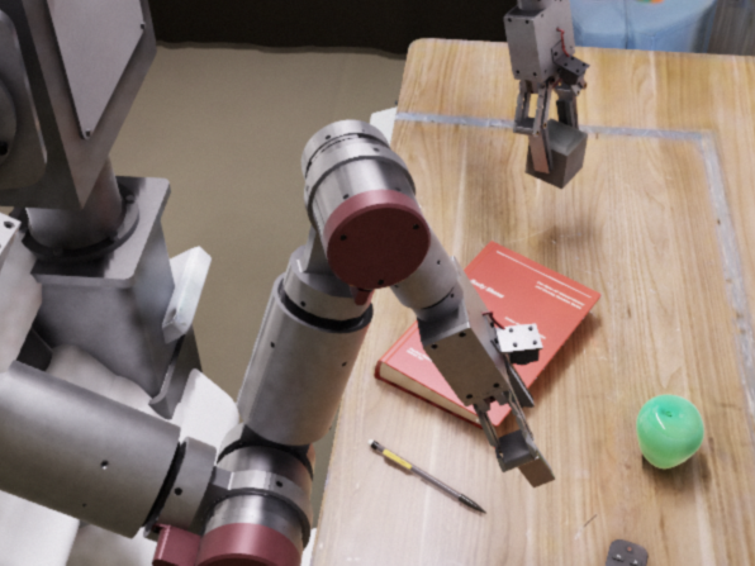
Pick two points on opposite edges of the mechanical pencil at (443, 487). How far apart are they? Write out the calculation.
Actual size ≈ 15.0 cm
Opposite edges: (368, 441), (486, 513)
Size in the image = √((486 − 368)² + (513 − 441)²) = 138 px
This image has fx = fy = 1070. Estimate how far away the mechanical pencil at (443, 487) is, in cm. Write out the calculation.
Distance = focal length × actual size ÷ size in the image = 1070 × 15.0 ÷ 138 = 116.3 cm
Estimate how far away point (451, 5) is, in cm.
311.1
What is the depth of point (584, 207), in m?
1.457
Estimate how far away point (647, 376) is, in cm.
123.9
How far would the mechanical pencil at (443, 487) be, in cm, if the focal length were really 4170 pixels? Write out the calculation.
Distance = focal length × actual size ÷ size in the image = 4170 × 15.0 ÷ 138 = 453.3 cm
